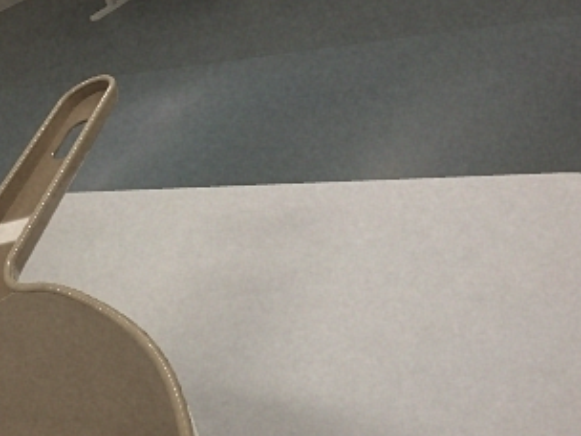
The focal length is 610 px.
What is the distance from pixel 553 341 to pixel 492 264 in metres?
0.054

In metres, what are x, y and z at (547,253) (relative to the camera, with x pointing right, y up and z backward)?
(0.123, -0.016, -0.318)

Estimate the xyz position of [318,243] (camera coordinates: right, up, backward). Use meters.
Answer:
(0.015, -0.014, -0.359)

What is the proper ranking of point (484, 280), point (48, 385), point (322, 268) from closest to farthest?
point (48, 385), point (484, 280), point (322, 268)

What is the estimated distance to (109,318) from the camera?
6.29 inches

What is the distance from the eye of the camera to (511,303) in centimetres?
29.5

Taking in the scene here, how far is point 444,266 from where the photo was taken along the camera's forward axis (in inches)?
12.73

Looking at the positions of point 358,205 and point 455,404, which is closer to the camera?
point 455,404

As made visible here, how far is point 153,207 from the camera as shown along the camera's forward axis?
430mm

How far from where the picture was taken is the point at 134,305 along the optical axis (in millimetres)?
341

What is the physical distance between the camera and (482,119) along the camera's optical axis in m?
1.994

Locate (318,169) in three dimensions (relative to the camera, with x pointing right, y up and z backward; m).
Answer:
(0.083, 0.153, -1.928)

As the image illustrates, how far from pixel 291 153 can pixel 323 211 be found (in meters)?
1.678

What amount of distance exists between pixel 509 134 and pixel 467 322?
171.4 cm

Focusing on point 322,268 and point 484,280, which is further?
point 322,268

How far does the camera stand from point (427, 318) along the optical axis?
0.296 meters

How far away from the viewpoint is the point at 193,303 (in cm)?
33.4

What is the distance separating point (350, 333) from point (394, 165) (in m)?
1.602

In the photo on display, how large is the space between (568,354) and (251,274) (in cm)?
15.5

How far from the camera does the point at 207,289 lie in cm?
34.1

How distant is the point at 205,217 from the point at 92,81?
14.5 centimetres

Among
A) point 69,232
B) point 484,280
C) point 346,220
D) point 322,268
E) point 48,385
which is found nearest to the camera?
point 48,385

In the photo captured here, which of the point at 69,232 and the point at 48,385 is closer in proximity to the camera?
the point at 48,385
